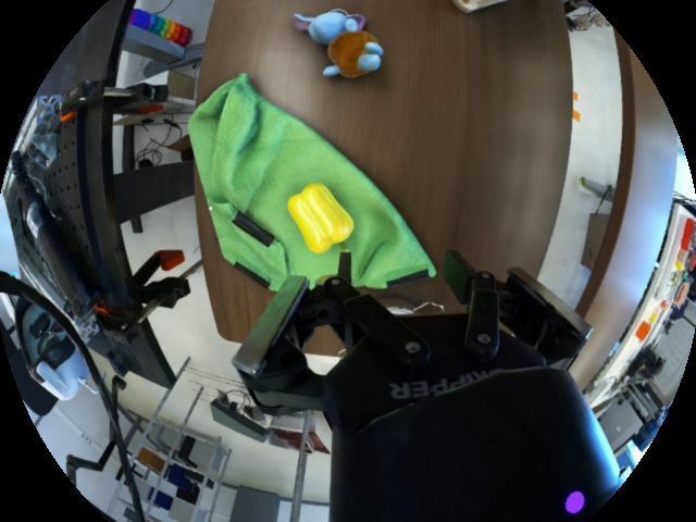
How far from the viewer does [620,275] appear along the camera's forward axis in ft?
0.403

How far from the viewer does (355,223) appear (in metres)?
0.242

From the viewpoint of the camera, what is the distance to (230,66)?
0.582 ft

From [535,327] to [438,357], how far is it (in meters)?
0.070

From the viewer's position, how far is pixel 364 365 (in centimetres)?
7.4

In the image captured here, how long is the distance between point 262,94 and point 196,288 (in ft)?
4.012

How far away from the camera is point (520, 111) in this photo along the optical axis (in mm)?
186

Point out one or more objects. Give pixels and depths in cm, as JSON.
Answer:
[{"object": "yellow bell pepper", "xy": [335, 225], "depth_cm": 19.8}]

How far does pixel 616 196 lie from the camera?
107 millimetres

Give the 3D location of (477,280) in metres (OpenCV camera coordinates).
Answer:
(0.067, 0.010, 0.113)

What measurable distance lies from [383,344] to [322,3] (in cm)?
30.1

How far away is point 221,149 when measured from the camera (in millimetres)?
194

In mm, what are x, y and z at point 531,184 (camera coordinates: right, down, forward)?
(214, -89, 219)

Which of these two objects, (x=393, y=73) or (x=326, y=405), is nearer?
(x=326, y=405)

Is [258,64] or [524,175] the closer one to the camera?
[258,64]

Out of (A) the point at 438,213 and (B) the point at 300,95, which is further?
(A) the point at 438,213

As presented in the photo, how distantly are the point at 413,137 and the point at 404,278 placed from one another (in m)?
0.144

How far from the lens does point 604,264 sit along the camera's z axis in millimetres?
124
